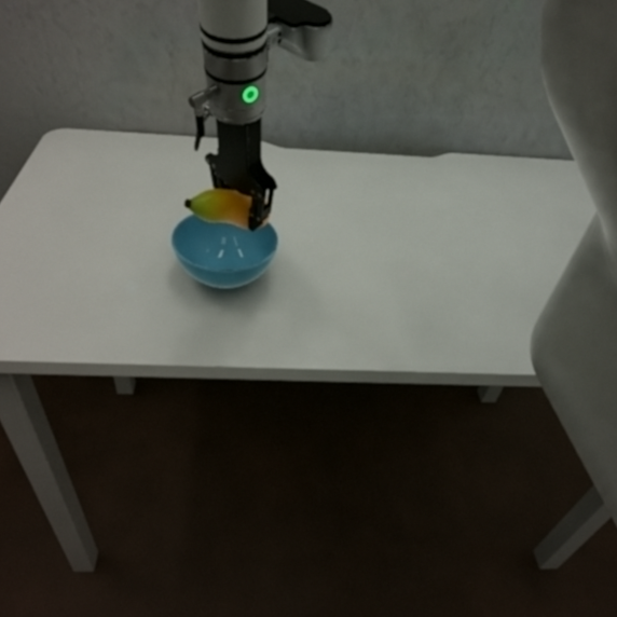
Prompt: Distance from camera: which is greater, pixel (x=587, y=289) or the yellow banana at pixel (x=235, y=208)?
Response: yellow banana at pixel (x=235, y=208)

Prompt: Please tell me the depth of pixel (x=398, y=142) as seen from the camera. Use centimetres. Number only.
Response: 115

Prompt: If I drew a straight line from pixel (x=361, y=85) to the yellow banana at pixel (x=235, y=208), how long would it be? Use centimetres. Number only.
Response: 58

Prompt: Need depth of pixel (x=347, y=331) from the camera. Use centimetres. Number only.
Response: 74

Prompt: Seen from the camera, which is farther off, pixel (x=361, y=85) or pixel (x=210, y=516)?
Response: pixel (x=210, y=516)

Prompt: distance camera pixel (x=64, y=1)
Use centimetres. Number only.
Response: 93

